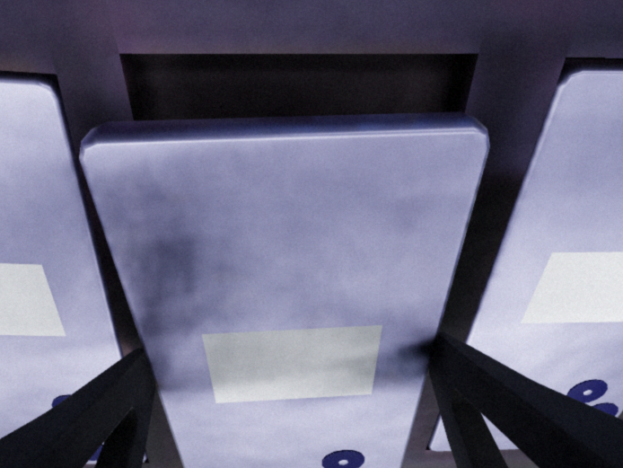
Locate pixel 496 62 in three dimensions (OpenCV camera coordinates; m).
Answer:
(0.040, -0.037, 0.094)

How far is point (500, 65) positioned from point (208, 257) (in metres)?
0.075

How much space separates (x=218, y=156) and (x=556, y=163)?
0.084 metres

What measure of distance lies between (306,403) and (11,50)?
112mm

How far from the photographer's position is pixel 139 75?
9.8cm

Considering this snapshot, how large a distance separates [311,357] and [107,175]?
6.6cm

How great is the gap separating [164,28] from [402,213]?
0.061 m

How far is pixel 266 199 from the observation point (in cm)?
8.2

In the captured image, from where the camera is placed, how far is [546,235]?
12.2 cm

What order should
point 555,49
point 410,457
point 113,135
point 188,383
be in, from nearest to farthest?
point 113,135
point 555,49
point 188,383
point 410,457

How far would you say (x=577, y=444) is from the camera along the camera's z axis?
6.3 centimetres

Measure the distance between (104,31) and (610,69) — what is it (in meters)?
0.108

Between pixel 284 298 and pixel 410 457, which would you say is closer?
pixel 284 298

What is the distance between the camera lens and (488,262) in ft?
0.417

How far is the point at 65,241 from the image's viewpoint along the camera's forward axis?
4.44 inches

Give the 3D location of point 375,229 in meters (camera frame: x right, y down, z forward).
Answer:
(0.013, -0.001, 0.089)

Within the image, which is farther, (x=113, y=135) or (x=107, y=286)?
(x=107, y=286)

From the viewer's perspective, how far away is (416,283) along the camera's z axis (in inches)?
3.90

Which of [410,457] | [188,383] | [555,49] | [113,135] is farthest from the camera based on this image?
[410,457]

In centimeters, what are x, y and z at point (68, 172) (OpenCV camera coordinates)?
(-5.8, -1.5, 10.1)

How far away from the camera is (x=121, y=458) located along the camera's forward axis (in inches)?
3.72

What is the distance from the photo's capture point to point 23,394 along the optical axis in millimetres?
149

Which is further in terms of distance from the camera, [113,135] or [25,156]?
[25,156]
